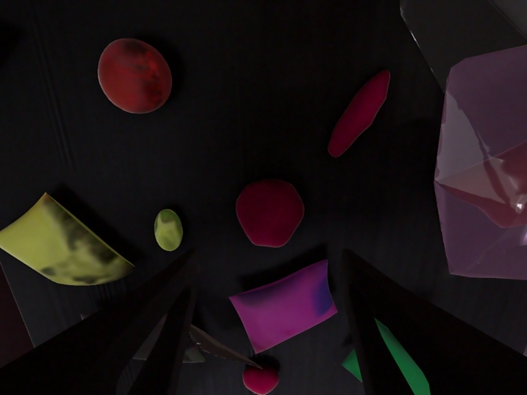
Input: Along the approach vector, what's the offset from the TCP to point (264, 135)?
Output: 5.9 centimetres.
Input: The gripper must shift which way to line up with the magenta packet at (305, 294), left or right?
Output: Right.
Input: What is the lateral distance, with direction, from the gripper tips to point (231, 383)?
Output: 2.9 centimetres left.
Input: Report the distance the red ball at (126, 71) lies ahead of the fingertips along the gripper's heading.
Output: 3.8 centimetres.
